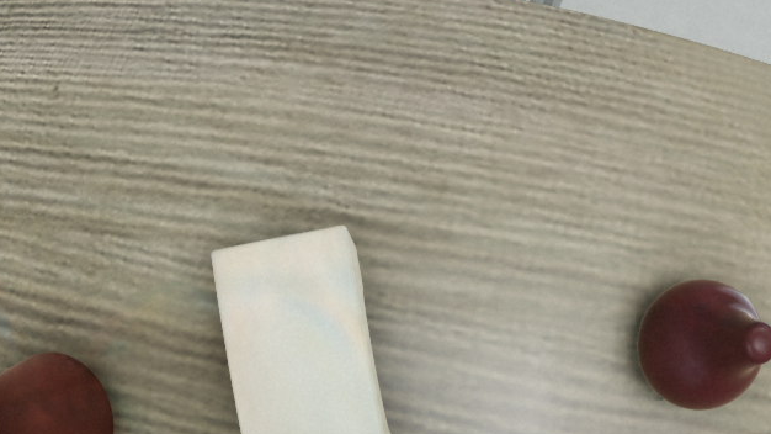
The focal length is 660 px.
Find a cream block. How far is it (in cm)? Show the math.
Position in the image: (287, 381)
Opposite edges: (233, 392), (374, 365)
Apparent size = sqrt((374 - 233)^2 + (392 - 365)^2) = 144 px
True size ≈ 3.0 cm
Distance from the camera = focal length * true size / apparent size = 660 * 3.0 / 144 = 13.8 cm
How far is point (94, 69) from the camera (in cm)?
17.0
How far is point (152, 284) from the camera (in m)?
0.163
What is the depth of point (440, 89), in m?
0.169
